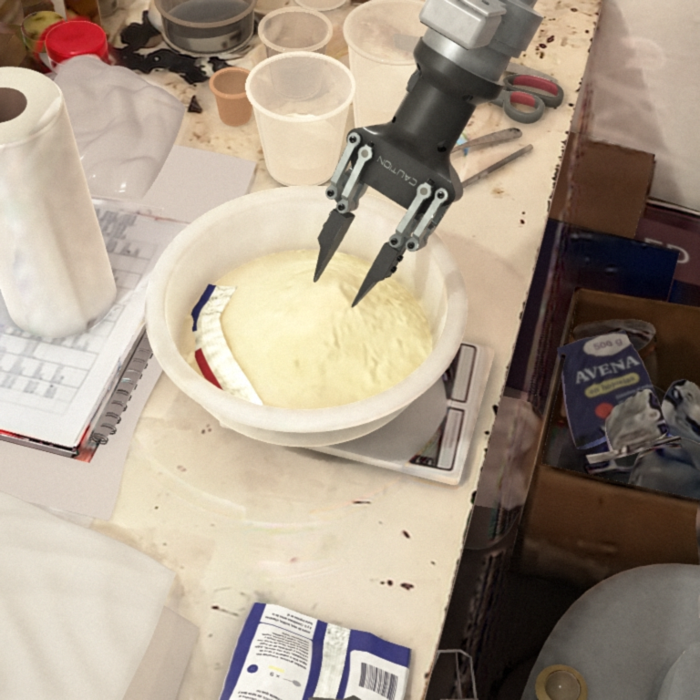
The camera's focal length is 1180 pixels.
> Along the viewing direction, how far away is the translucent tub located at (x=294, y=111)? Reply in plain English.
1.25 m.
> Along the viewing direction, how far away is the white curved strip located at (x=213, y=344)? Reply in plain English.
0.99 m.
> Along the viewing direction, how far away is the point at (x=641, y=285)? Reply in plain English.
1.83 m.
> Along the viewing direction, how far away is the point at (x=629, y=284)? Reply in plain English.
1.84 m.
> Along the viewing direction, how far away is the point at (x=558, y=56)? Reply in plain English.
1.39 m.
> Along the viewing direction, how far away is the point at (x=684, y=642)? Reply in plain English.
1.46 m.
> Distance of the point at (x=587, y=147) from the lens? Reply in plain English.
The camera is 1.71 m from the point at (x=587, y=147).
